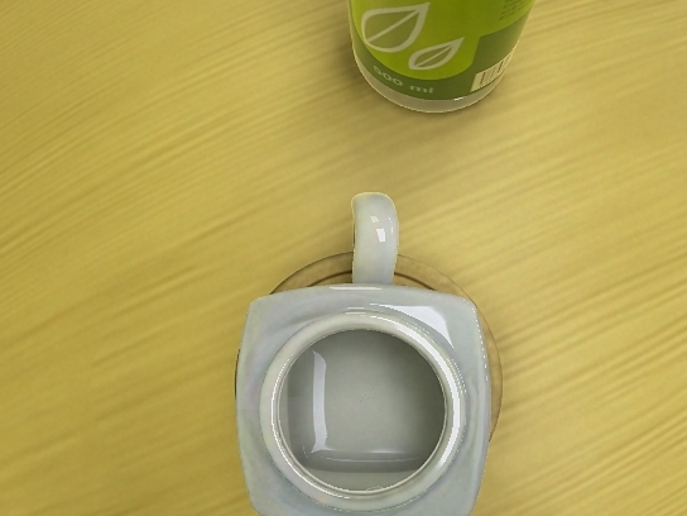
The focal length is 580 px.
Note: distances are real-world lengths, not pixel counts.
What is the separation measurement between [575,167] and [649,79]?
0.06m

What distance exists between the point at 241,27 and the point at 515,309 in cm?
16.3

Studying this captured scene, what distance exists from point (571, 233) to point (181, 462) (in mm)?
175

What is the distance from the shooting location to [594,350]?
205 mm

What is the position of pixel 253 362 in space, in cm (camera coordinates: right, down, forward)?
(-2.3, 2.6, 14.5)

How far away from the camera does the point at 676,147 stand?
0.705 feet

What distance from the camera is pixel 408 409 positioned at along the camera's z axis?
0.20m

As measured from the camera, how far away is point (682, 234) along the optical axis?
209 mm

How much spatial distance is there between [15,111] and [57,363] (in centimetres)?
12.0

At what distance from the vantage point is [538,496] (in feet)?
0.65

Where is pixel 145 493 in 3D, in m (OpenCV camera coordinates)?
(-0.080, 0.091, 0.209)

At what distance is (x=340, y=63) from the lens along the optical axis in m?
0.23

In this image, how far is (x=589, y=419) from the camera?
20.1cm

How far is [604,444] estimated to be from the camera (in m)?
0.20

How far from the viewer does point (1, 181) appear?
9.28 inches

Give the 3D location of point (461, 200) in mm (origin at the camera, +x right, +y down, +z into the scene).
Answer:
(45, -22, 218)
